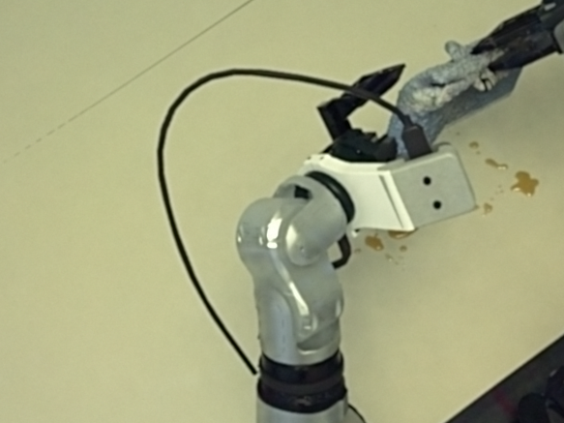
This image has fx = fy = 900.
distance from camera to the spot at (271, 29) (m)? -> Depth: 1.210 m.
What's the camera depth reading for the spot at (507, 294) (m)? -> 1.011 m or so.
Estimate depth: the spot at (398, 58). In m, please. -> It's roughly 1.159 m from the lens.
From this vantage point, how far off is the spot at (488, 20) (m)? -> Its depth is about 1.162 m.
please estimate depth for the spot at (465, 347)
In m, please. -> The spot at (465, 347) sits about 0.994 m away.
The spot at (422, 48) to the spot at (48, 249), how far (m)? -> It's about 0.541 m.
